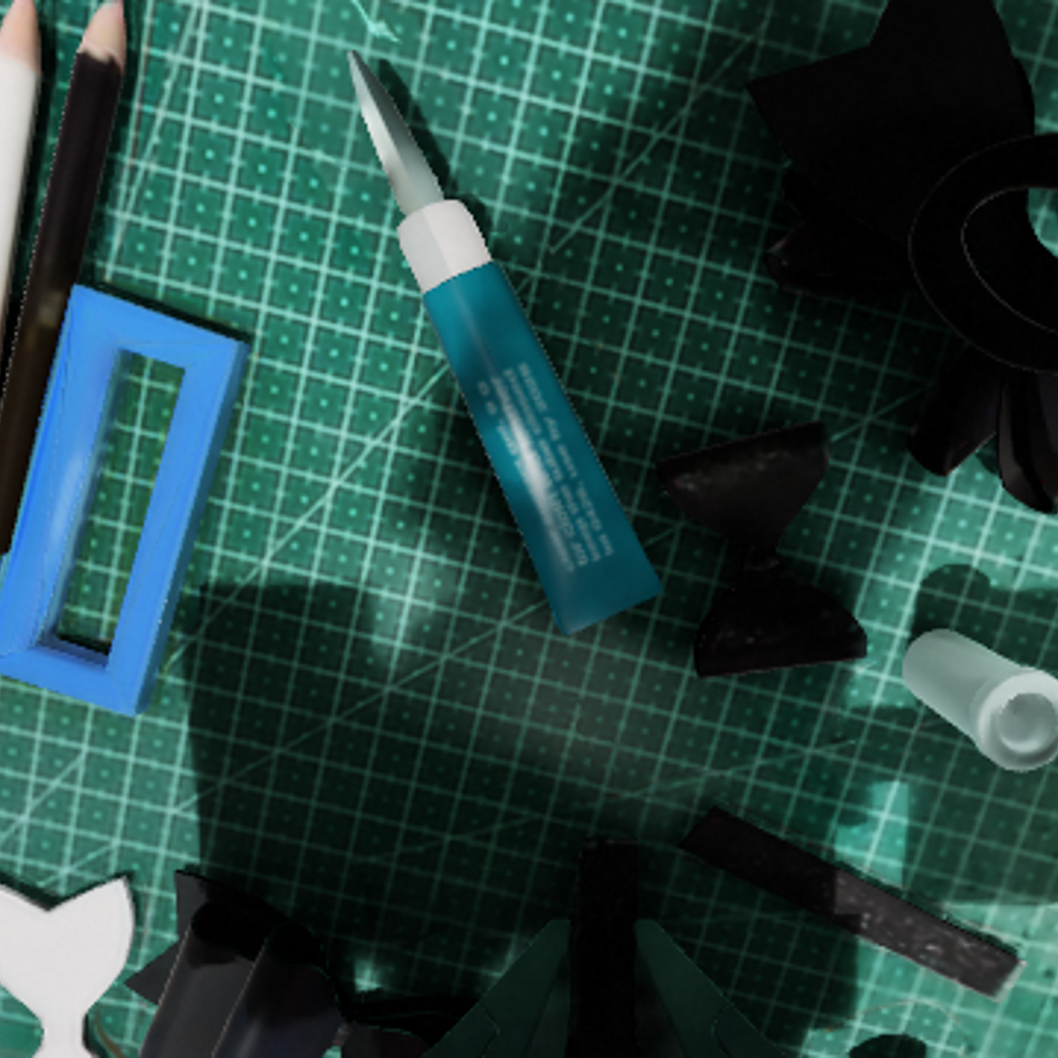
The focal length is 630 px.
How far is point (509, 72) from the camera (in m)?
0.12
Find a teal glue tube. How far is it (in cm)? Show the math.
Location: (580, 506)
Endpoints: (447, 279), (613, 613)
Span in pixels = sqrt((613 - 447)^2 + (613 - 279)^2) = 373 px
Actual span: about 7.0 cm
Distance = focal length * actual span / span in pixels = 630 * 7.0 / 373 = 11.8 cm
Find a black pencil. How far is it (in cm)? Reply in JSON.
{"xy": [74, 207], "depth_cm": 11.7}
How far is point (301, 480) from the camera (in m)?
0.13
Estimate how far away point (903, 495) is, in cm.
12.9
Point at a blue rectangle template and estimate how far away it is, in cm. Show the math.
Location: (24, 609)
Endpoints: (54, 690), (162, 315)
Span in pixels = sqrt((162 - 54)^2 + (690 - 315)^2) = 390 px
Actual span: about 8.0 cm
Distance = focal length * actual span / span in pixels = 630 * 8.0 / 390 = 12.9 cm
